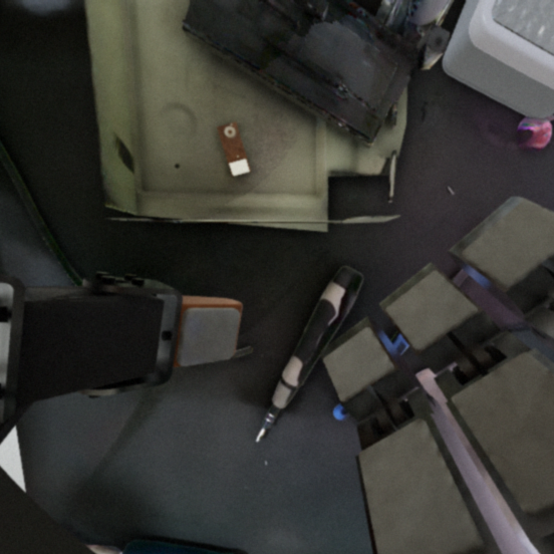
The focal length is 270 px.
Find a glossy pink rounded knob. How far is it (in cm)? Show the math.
Location: (532, 136)
Opposite edges: (516, 133), (550, 137)
Span in pixels = sqrt((550 - 516)**2 + (137 - 133)**2) = 34 px
Real span ~ 2.4 cm
Depth = focal length * real span / span in pixels = 270 * 2.4 / 34 = 19.1 cm
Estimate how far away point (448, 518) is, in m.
0.065
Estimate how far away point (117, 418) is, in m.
0.204
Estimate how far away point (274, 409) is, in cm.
20.1
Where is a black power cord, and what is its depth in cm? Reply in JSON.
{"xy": [17, 181], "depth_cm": 17.2}
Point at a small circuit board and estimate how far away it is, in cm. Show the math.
Location: (239, 165)
Opposite edges: (226, 124), (241, 174)
Span in pixels = sqrt((241 - 226)**2 + (174 - 124)**2) = 52 px
Real span ~ 3.2 cm
Depth = focal length * real span / span in pixels = 270 * 3.2 / 52 = 16.6 cm
